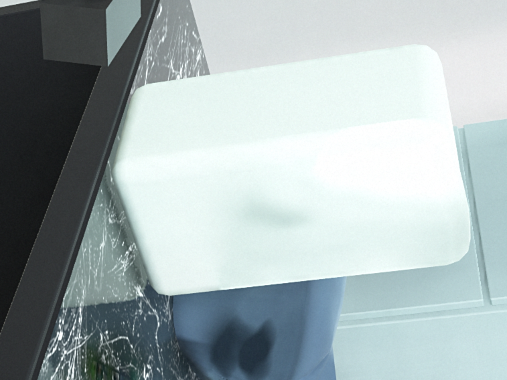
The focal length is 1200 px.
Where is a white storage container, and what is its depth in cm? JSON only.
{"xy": [264, 204], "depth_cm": 78.0}
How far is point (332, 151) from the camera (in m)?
0.755
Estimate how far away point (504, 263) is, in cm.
142.1
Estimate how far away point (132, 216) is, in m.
0.803
